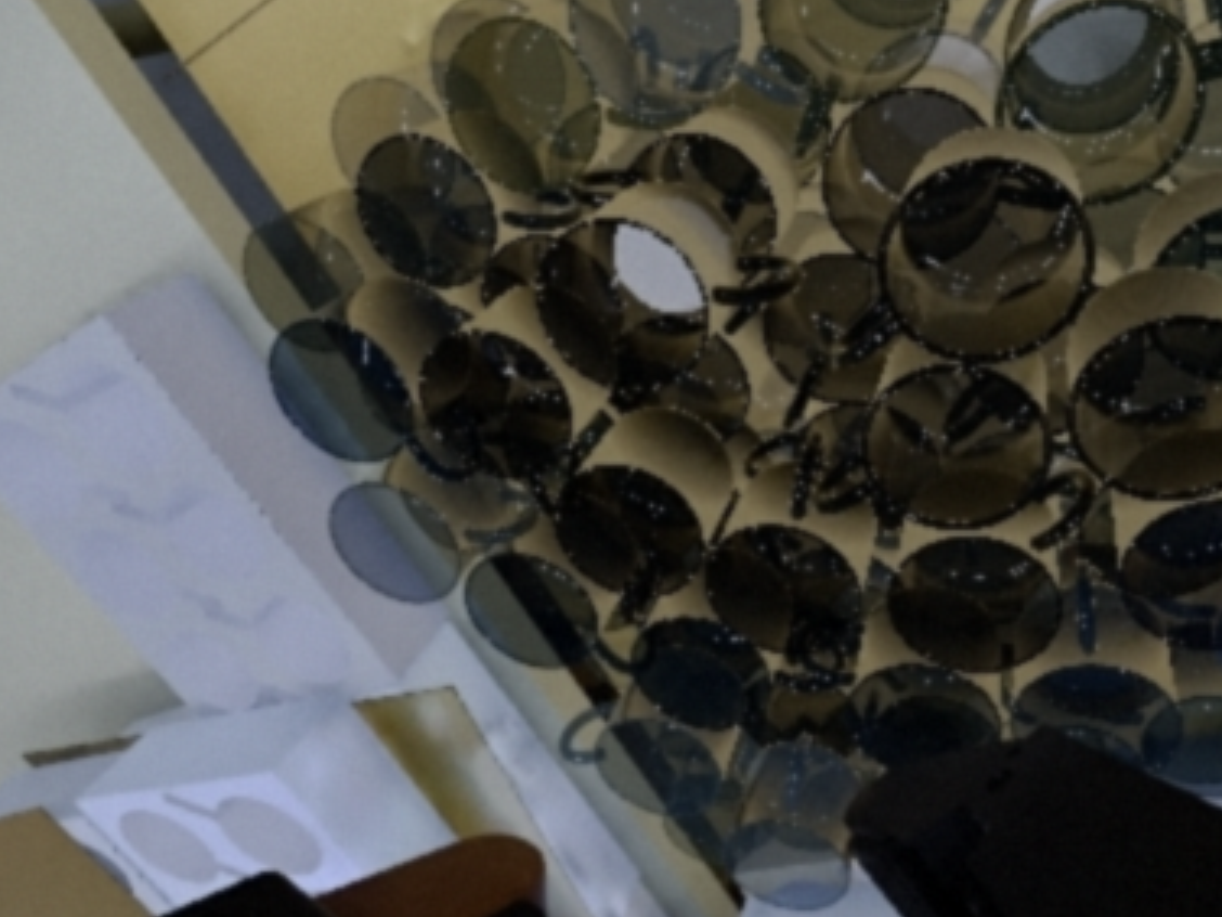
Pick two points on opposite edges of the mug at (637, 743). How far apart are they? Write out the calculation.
Actual size ≈ 7.1 cm
Edge pixels: (579, 715), (721, 783)
Apparent size = √((721 - 579)² + (783 - 715)²) = 157 px
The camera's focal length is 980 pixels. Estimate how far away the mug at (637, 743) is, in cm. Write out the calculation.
Distance from the camera = focal length · actual size / apparent size = 980 · 7.1 / 157 = 44.3 cm
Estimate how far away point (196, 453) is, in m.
0.445
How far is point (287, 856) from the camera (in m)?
0.517
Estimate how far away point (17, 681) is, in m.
0.692
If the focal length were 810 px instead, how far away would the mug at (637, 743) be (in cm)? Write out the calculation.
Distance from the camera = focal length · actual size / apparent size = 810 · 7.1 / 157 = 36.6 cm
